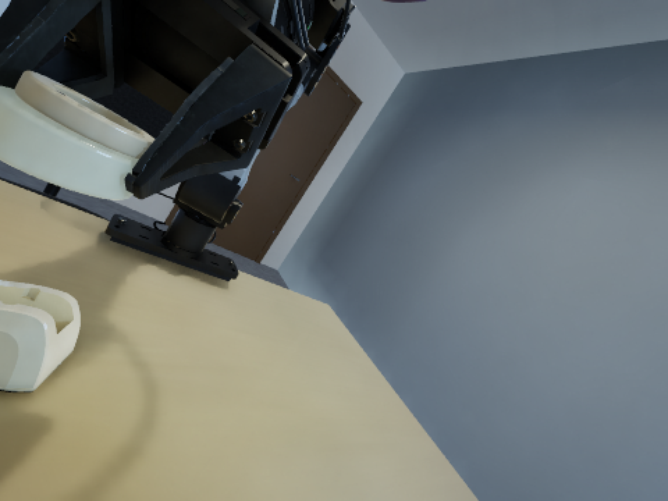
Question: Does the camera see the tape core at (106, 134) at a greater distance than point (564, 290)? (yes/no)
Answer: No

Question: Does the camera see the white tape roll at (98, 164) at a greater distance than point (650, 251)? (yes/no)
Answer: No

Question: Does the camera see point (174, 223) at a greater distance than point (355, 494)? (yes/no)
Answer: Yes

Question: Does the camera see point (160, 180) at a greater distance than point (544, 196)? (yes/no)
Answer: No

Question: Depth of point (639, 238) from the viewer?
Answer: About 1197 millimeters

